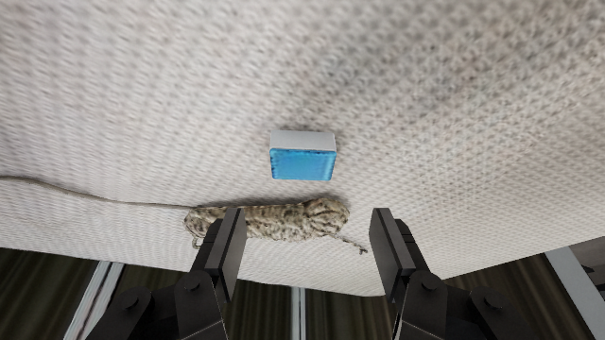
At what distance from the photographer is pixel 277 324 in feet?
2.374

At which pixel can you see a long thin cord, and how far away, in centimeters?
(149,205), 24.9 centimeters

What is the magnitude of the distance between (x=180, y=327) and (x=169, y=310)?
0.040 ft

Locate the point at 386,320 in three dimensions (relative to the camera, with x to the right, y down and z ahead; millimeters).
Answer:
(245, 441, 756)

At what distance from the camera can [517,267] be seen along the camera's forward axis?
2.674 ft

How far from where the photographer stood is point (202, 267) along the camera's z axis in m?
0.100

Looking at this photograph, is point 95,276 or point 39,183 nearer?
point 39,183

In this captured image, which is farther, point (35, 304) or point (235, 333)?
point (235, 333)

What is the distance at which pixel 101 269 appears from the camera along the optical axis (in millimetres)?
484

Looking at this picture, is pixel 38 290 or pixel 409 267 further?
pixel 38 290

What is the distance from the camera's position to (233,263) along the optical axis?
11.0 centimetres

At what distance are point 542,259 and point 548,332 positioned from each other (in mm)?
218

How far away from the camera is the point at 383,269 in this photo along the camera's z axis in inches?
4.45

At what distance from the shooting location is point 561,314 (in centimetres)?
73.3

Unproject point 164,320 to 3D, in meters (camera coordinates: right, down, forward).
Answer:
(-0.045, 0.049, 0.085)

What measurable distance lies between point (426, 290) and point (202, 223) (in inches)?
8.25

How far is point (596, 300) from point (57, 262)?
1.312 m

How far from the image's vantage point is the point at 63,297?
45.1 centimetres
